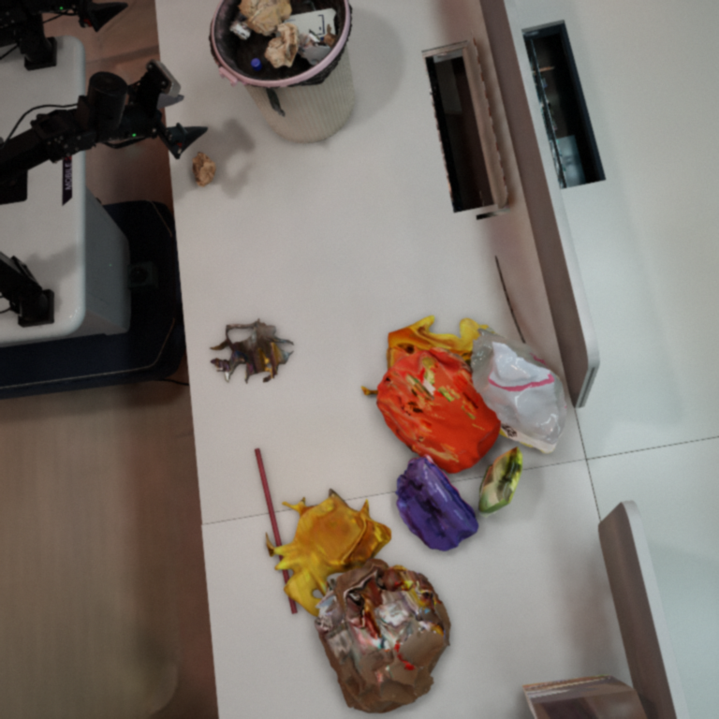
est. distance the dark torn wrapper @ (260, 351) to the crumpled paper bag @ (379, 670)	61 centimeters
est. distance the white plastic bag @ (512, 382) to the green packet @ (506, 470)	18 centimeters
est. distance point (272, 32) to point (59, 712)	177 centimeters
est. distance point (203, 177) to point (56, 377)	92 centimeters
